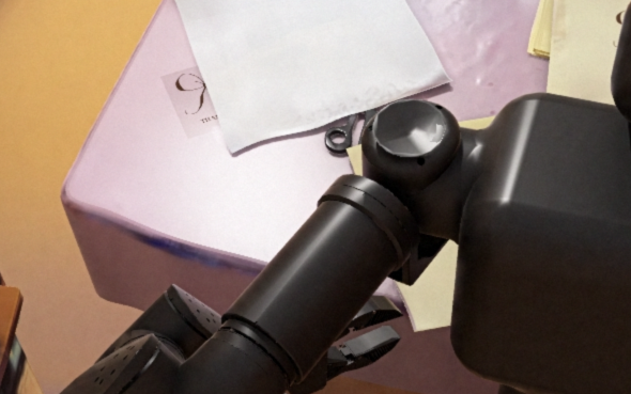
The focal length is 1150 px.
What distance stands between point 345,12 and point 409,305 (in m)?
0.534

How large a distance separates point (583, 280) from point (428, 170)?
0.159 metres

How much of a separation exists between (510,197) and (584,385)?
0.199 meters

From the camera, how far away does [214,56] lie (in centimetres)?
168.3

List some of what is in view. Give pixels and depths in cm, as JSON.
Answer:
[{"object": "white paper sheet", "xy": [261, 37], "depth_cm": 170.4}, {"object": "translucent bow sticker", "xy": [198, 97], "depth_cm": 163.5}, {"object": "black handled scissors", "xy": [342, 150], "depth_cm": 155.4}]

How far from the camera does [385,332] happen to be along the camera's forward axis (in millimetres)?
1349

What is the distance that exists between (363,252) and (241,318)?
116mm

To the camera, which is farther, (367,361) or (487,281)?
(367,361)

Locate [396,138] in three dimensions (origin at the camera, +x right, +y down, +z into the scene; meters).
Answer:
(0.069, -0.050, 0.978)

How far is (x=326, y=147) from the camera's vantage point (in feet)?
5.132

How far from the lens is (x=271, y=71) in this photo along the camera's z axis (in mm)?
1659

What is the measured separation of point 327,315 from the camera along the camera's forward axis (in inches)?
36.43

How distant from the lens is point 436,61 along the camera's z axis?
1.650 metres

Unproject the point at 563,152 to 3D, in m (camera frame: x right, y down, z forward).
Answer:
(0.204, -0.037, 0.947)

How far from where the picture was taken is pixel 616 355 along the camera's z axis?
37.36 inches

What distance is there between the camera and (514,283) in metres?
0.925

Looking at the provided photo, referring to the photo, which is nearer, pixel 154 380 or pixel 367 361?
pixel 154 380

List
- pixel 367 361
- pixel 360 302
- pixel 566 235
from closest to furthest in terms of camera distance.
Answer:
1. pixel 566 235
2. pixel 360 302
3. pixel 367 361
